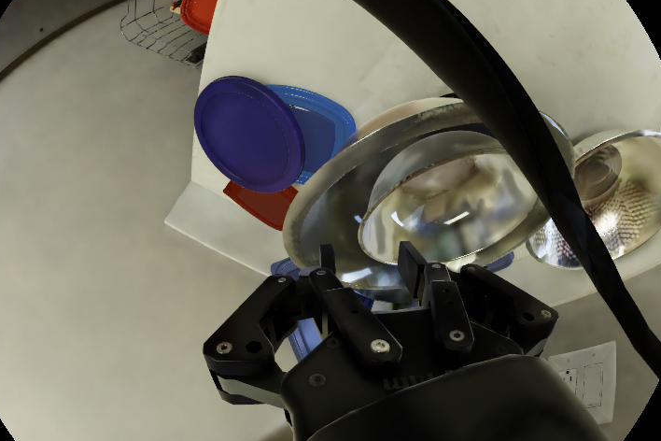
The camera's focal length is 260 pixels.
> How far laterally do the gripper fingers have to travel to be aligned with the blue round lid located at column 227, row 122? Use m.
left by 0.157
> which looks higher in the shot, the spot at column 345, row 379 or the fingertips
the fingertips
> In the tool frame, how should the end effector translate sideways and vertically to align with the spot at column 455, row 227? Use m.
right by 0.145, down by 0.026
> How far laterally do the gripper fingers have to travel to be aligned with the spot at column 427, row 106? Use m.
right by 0.042
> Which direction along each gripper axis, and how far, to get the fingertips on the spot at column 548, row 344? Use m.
right by 0.358, down by 0.212, forward by 0.051
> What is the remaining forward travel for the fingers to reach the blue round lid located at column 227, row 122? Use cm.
19.5
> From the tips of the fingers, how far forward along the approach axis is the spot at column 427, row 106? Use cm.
1.3
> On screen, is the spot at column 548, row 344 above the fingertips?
no
